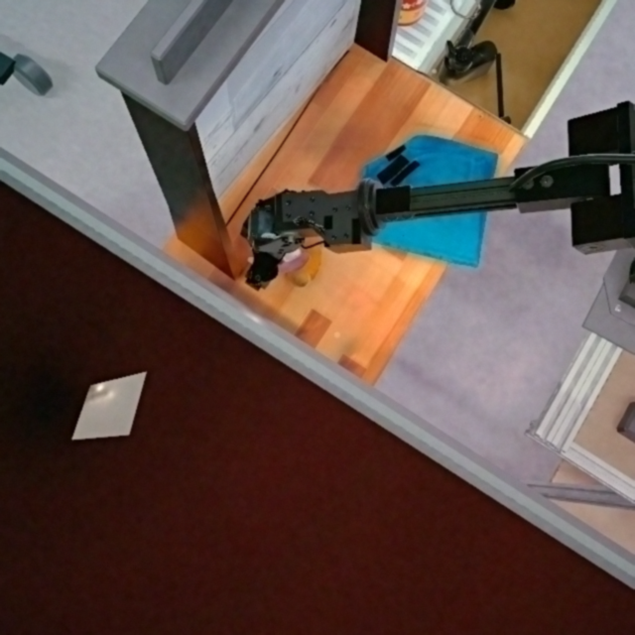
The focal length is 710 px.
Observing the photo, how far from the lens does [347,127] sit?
0.860 metres

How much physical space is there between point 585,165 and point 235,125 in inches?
13.59

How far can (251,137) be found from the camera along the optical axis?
2.550 ft

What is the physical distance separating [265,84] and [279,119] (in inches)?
4.42

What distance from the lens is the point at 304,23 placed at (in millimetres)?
692

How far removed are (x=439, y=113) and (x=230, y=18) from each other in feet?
1.458

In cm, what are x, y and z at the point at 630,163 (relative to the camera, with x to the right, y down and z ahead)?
(21.8, -10.7, 49.3)

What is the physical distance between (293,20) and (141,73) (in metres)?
0.245

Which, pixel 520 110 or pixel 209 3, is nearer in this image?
pixel 209 3

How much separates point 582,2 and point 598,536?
77.8 centimetres

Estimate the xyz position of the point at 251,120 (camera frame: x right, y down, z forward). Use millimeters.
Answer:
(-69, -206, 742)

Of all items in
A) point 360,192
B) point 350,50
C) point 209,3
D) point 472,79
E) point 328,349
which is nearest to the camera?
point 209,3

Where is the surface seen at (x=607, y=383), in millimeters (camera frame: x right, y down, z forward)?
(485, 110, 1184)

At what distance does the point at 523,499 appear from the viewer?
0.638 meters

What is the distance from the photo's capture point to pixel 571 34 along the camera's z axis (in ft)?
3.320

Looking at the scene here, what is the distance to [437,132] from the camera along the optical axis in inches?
34.08

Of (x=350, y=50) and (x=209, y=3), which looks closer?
(x=209, y=3)

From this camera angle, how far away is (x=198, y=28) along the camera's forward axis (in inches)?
18.09

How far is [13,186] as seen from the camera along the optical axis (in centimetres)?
76.8

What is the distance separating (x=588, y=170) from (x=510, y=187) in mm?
58

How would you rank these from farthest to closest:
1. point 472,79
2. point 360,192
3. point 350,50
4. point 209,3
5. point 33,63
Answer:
point 33,63, point 472,79, point 350,50, point 360,192, point 209,3

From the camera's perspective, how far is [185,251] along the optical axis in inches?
32.16
